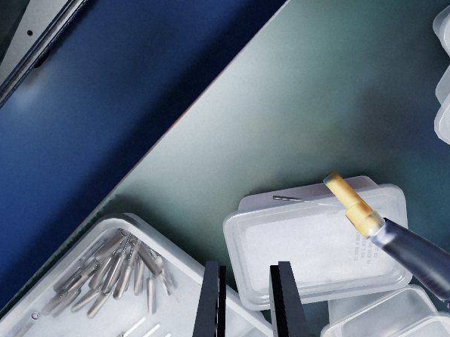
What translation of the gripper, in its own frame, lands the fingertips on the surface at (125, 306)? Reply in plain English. 0.132 metres left, 0.267 metres down and 0.269 metres forward from the fingertips.
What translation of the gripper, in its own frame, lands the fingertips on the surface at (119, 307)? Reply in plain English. 0.140 metres left, 0.269 metres down and 0.269 metres forward from the fingertips.
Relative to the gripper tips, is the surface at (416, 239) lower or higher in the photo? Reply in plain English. In the photo, the surface at (416, 239) appears higher than the gripper tips.
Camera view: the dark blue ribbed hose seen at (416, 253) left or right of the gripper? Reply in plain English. Looks like right.
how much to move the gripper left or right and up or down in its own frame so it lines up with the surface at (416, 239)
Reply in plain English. The in-plane displacement from the gripper axis to the surface at (416, 239) amounts to 0.127 metres right and 0.082 metres down.
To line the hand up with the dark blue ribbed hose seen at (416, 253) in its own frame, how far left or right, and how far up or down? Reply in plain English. The alignment correction needed for the dark blue ribbed hose seen at (416, 253) in the tool frame is 0.126 metres right and 0.090 metres down.
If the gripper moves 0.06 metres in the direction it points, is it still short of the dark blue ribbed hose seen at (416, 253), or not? yep
